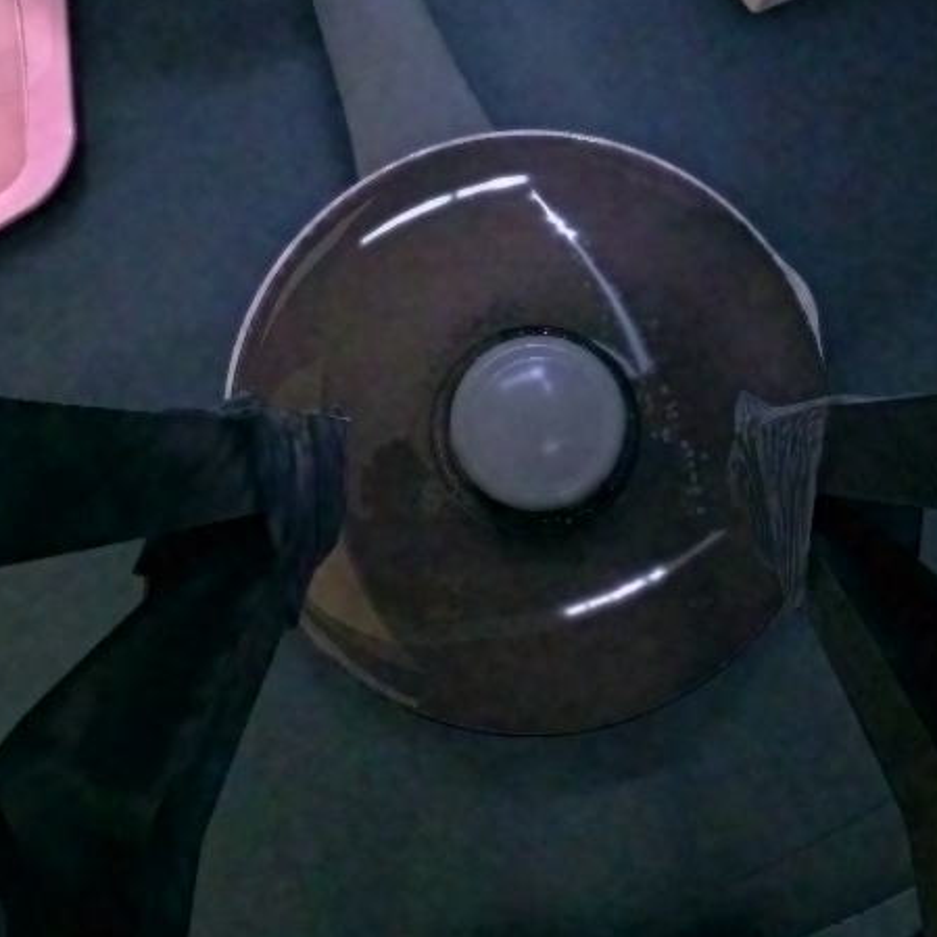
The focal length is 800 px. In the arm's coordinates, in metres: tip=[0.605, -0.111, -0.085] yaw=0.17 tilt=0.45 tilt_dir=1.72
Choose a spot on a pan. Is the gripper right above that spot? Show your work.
Pan: at (370, 63)
Where the gripper would land: (533, 443)
Offset right in the image ≈ -0.032 m
Offset up in the image ≈ 0.080 m
Image right, in the arm's axes = (cos(yaw), sin(yaw)) = (cos(0.17), sin(0.17)) = (0.986, 0.169)
Image up, in the arm's axes = (-sin(yaw), cos(yaw)) = (-0.169, 0.986)
Move = offset right × image right + offset up × image up = -0.032 × (0.986, 0.169) + 0.080 × (-0.169, 0.986) = (-0.045, 0.073) m
Target = tip + move = (0.605, -0.111) + (-0.045, 0.073) = (0.560, -0.038) m
Length of the move = √((-0.045)² + 0.073²) = 0.086 m
Lined up (within 0.02 m)? 0.086 ≥ 0.02, so no
